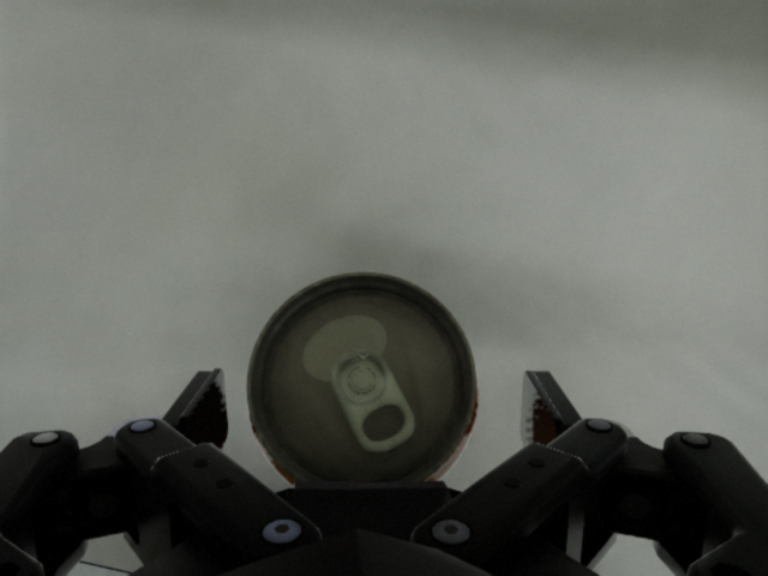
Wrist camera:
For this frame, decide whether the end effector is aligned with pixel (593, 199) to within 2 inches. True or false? False
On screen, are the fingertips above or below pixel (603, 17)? Below
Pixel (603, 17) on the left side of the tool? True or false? False
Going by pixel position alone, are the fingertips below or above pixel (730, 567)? Above
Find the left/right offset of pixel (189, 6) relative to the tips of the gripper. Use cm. Left 9.3 centimetres
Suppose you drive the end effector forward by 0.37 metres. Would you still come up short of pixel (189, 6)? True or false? False
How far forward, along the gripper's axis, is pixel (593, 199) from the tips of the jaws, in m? 0.096 metres
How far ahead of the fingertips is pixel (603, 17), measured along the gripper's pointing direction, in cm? 15.0 centimetres
